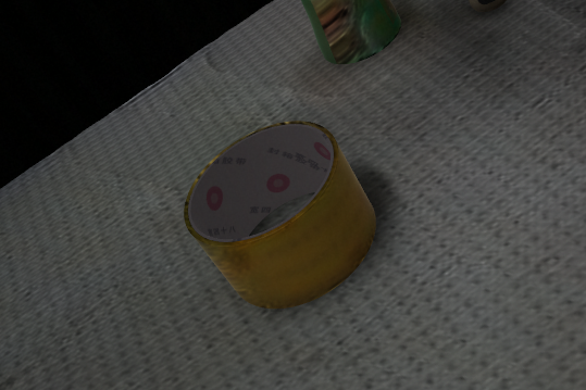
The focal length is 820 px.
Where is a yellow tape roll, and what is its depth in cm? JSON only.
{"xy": [275, 272], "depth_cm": 39.6}
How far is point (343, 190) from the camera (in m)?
0.40
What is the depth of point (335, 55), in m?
0.55
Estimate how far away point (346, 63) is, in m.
0.55
